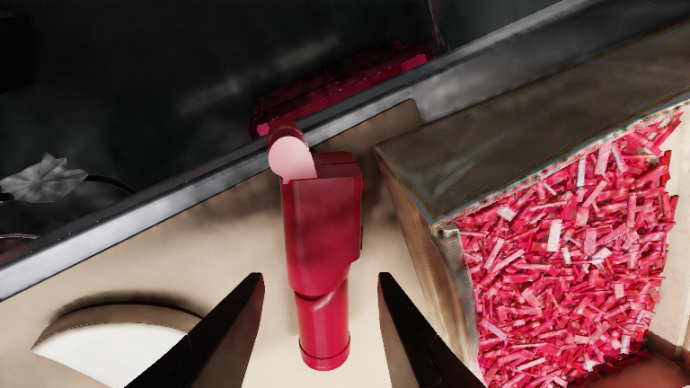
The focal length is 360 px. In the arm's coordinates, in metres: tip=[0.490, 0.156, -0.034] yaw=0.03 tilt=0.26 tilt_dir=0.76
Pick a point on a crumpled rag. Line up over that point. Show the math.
Crumpled rag: at (37, 187)
Going straight down, the gripper lands at: (316, 255)
Offset right in the image ≈ -0.225 m
Offset up in the image ≈ -0.052 m (measured in the arm's xy plane; from this camera angle, the point appears above the landing spot)
Image right, in the arm's axes = (cos(yaw), sin(yaw)) = (cos(0.03), sin(0.03)) = (1.000, 0.030)
Image up, in the arm's axes = (-sin(yaw), cos(yaw)) = (-0.030, 1.000)
Move = offset right · image right + offset up · image up = -0.225 · (1.000, 0.030) + (-0.052) · (-0.030, 1.000) = (-0.223, -0.059) m
New position = tip + move = (0.490, 0.156) + (-0.223, -0.059) = (0.267, 0.097) m
Distance to move = √((-0.223)² + (-0.059)²) = 0.231 m
Lined up before moving (within 0.02 m)? 0.231 ≥ 0.02, so no
